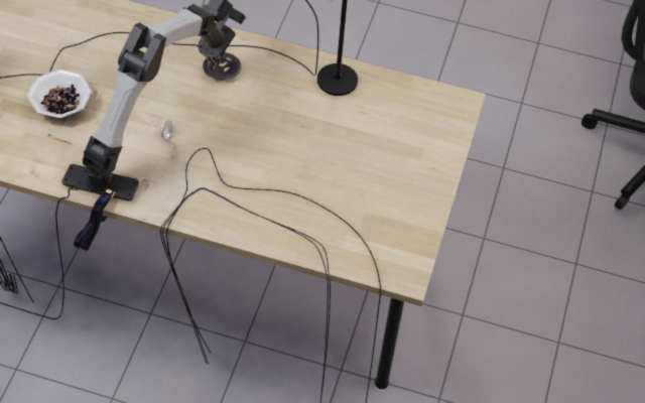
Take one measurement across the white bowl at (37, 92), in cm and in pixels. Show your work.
Physical span: about 16.7 cm
Edges: (32, 104), (87, 82)
Apparent span = sqrt((87 - 32)^2 + (104 - 82)^2) = 59 px
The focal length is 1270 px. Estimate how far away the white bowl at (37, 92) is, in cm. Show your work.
Distance from the camera = focal length * physical span / apparent span = 1270 * 16.7 / 59 = 359.5 cm
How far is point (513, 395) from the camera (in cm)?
397.1
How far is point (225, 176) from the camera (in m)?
3.478
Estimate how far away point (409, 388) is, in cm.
396.7
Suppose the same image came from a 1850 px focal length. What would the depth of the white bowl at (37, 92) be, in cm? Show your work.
Distance from the camera = focal length * physical span / apparent span = 1850 * 16.7 / 59 = 523.6 cm
